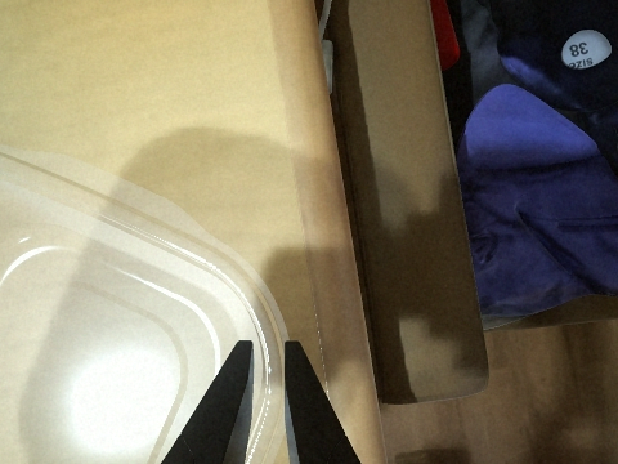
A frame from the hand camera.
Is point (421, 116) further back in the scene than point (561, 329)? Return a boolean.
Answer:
false
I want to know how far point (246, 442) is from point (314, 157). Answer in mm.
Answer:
approx. 172 mm
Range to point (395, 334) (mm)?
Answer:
approx. 339 mm
